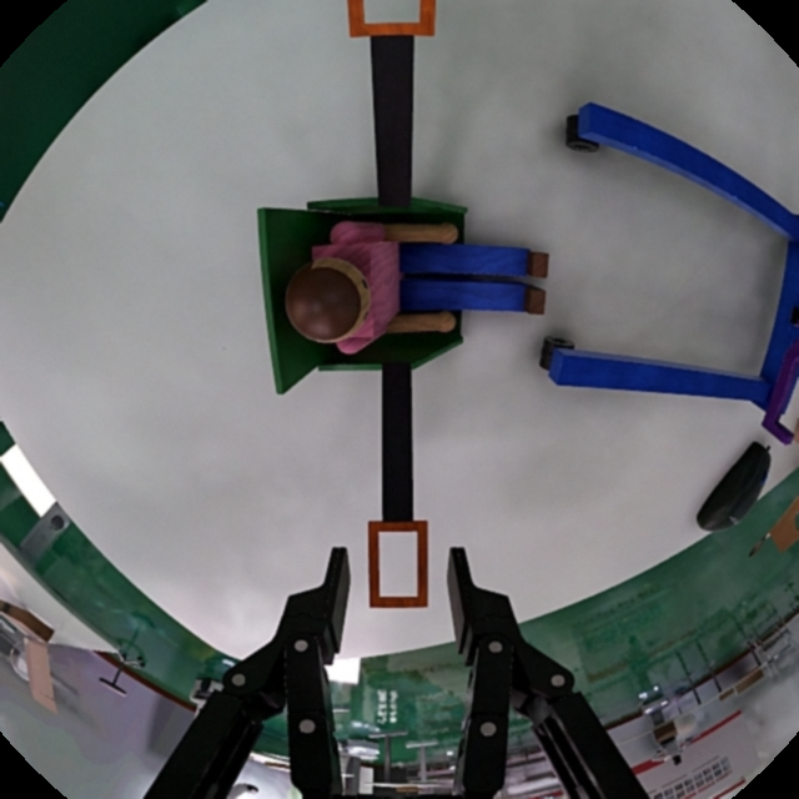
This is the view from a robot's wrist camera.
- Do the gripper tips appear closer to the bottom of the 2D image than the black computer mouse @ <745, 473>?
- yes
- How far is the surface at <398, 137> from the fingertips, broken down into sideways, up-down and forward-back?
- right 0 cm, up 15 cm, forward 1 cm
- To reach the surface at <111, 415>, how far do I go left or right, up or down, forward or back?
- left 22 cm, up 2 cm, forward 9 cm
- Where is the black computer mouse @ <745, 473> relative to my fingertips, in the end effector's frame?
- right 33 cm, down 3 cm, forward 8 cm
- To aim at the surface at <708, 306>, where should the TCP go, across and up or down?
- right 22 cm, up 11 cm
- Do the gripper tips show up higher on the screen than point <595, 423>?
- no
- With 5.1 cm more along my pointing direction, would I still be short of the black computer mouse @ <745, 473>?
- yes
